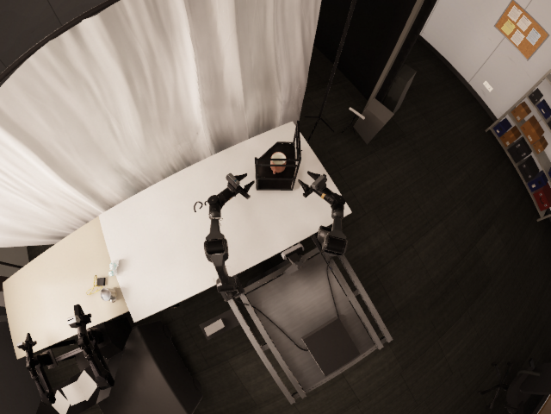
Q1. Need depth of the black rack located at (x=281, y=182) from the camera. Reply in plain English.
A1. About 155 centimeters.

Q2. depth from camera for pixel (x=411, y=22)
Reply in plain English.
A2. Looks like 147 centimeters.

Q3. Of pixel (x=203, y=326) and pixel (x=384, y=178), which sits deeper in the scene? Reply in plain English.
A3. Pixel (x=384, y=178), I'd say.

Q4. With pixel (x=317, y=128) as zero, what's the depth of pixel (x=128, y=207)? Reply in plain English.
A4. -113 centimeters, approximately.

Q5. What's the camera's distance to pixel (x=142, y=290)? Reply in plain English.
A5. I'd estimate 132 centimeters.

